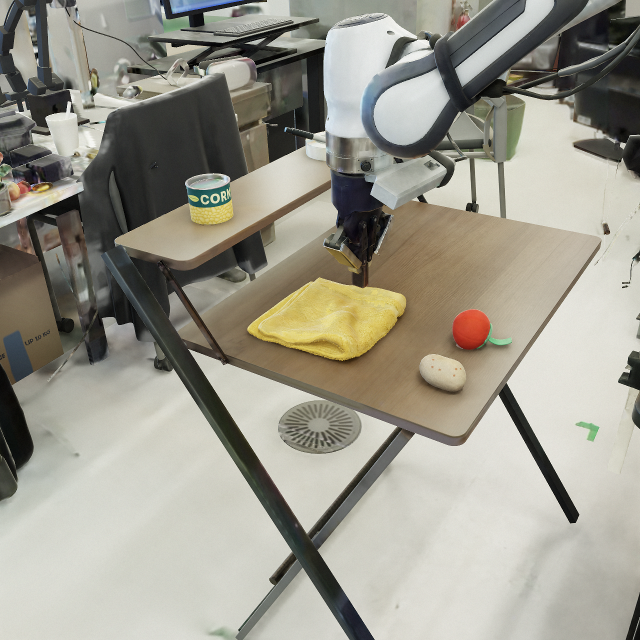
Operator: What's nearer the camera in this picture, point (487,568) or the beige potato at (430,367)?
Robot: The beige potato at (430,367).
Operator: What's the as-the-crow-flies distance from the beige potato at (430,367) to point (487,568)? Write numbers in words.
Robot: Eighty-two centimetres.
Operator: Guess how far the yellow towel at (340,334) is from the lens. Write numbers in words.
Robot: Ninety-four centimetres.
